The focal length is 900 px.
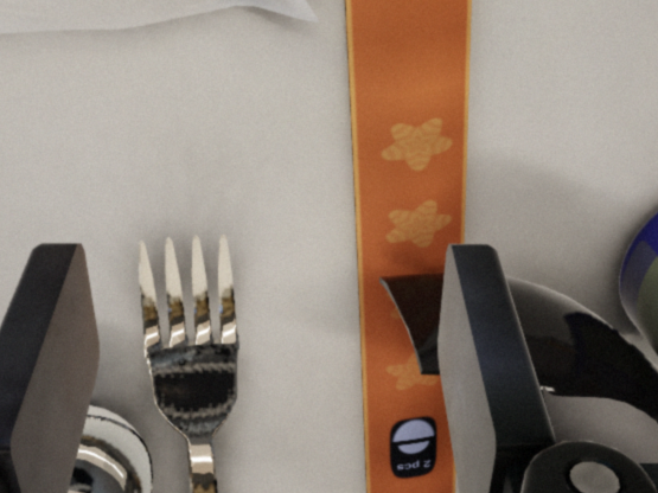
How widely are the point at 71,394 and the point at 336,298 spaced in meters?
0.128

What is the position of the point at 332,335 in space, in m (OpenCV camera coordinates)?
(0.001, 0.024, 0.242)

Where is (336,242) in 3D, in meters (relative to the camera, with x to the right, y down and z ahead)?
(0.002, -0.001, 0.226)

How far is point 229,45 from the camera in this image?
19.5 centimetres

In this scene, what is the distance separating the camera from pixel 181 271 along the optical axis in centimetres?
22.3

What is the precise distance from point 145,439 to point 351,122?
0.358ft

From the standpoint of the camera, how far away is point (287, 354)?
24.3cm

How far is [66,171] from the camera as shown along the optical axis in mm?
204

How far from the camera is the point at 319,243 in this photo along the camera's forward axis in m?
0.226

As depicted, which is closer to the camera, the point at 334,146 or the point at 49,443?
the point at 49,443

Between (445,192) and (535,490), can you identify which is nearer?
(535,490)

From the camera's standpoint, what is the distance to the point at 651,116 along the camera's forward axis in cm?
22.3

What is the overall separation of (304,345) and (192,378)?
0.102 ft

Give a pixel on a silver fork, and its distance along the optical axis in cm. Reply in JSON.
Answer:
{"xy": [202, 404], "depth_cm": 23.7}

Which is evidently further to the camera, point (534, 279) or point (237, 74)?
point (534, 279)

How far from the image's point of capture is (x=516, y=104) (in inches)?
8.45

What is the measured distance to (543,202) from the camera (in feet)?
0.757

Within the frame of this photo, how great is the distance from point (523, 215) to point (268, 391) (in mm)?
84
